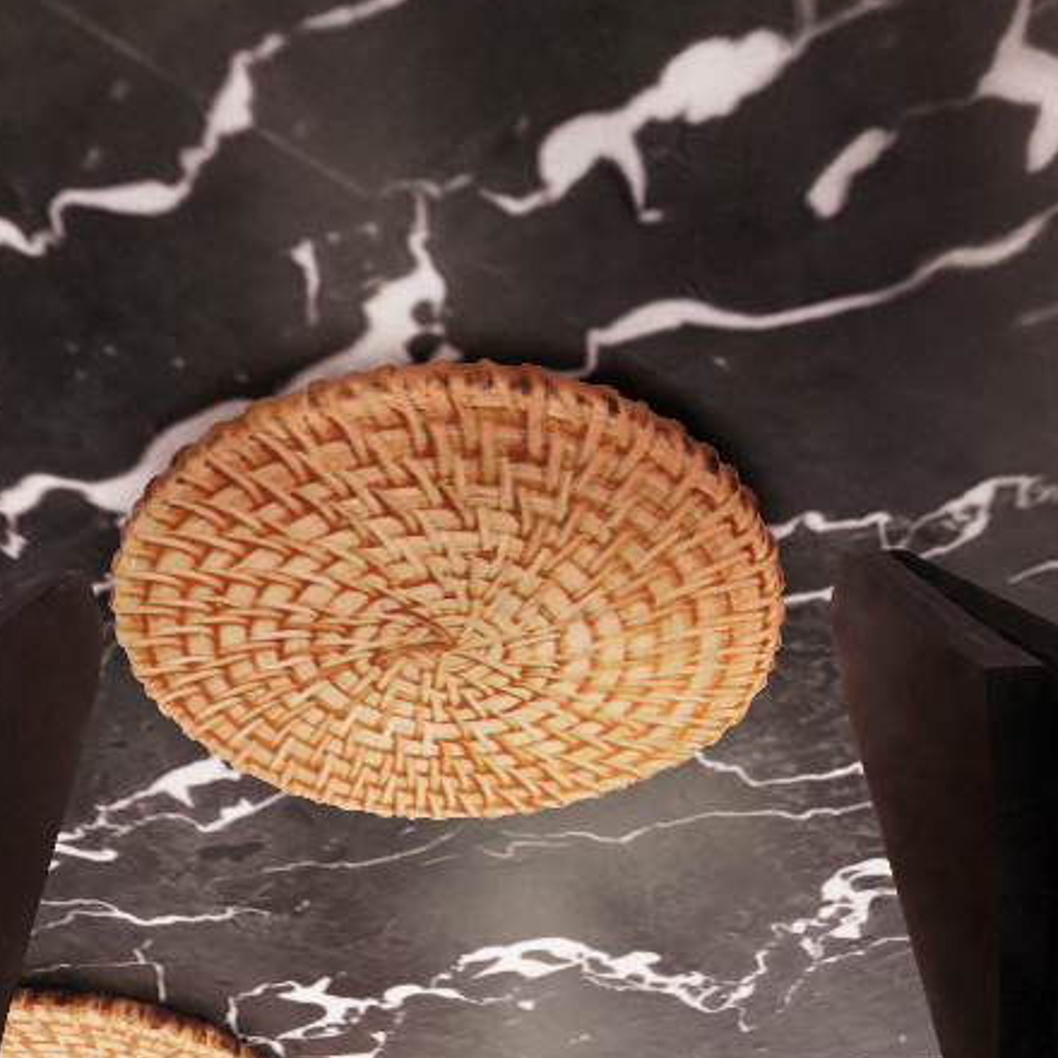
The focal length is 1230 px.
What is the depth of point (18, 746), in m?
0.129
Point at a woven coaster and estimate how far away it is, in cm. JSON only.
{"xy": [626, 568], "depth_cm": 17.3}
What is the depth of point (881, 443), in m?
0.167
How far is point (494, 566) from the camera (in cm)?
17.3
